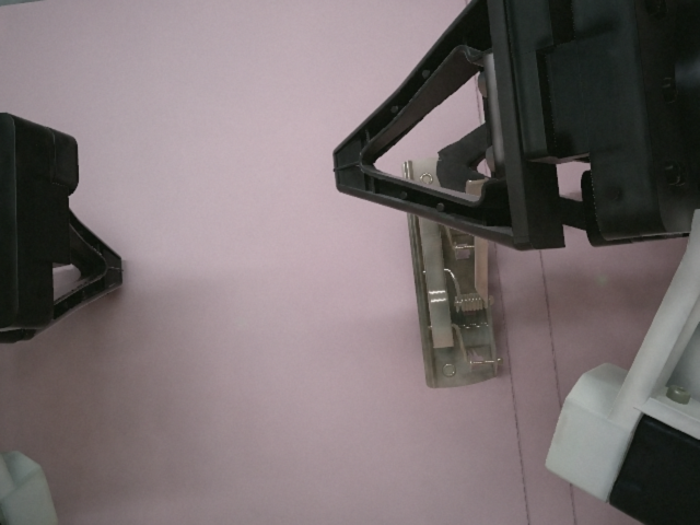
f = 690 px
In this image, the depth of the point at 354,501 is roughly 29.2 centimetres.
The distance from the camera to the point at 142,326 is 30.9 centimetres.
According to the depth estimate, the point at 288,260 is 30.8 centimetres from the camera.
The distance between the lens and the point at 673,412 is 17.6 centimetres.
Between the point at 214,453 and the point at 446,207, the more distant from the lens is the point at 214,453.
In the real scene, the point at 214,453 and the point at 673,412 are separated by 19.2 centimetres, point to point.
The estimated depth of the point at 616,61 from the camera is 14.9 centimetres.
